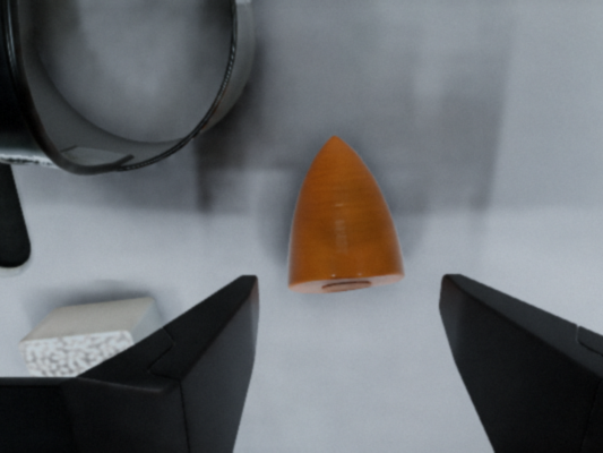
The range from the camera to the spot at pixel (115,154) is 10.8 centimetres.
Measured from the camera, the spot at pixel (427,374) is 16.1 centimetres away.
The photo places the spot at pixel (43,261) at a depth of 14.9 centimetres.
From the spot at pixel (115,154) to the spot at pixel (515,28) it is 11.1 centimetres.
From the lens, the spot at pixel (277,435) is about 17.4 centimetres away.
